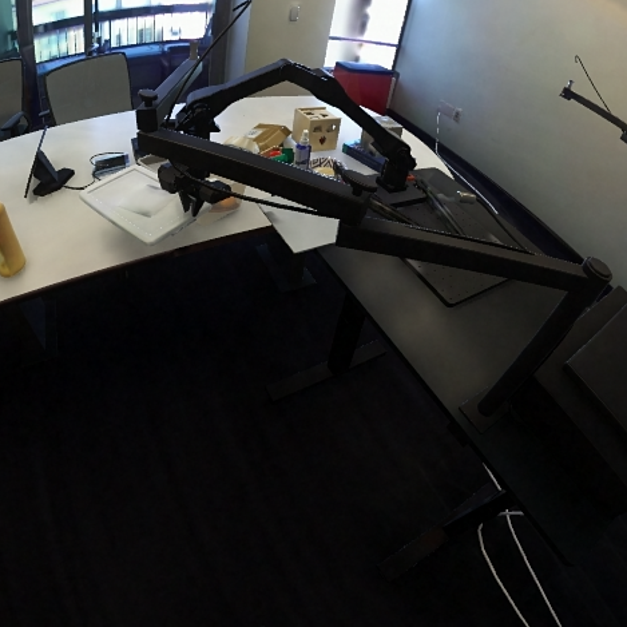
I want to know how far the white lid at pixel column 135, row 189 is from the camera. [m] Approx. 0.90 m.
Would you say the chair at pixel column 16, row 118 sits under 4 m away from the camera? Yes.
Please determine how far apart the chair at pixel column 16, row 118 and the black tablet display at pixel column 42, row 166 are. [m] Approx. 1.23 m.
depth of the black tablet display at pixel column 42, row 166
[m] Approx. 1.07 m.
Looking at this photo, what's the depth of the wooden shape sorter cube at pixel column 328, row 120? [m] Approx. 1.37 m.
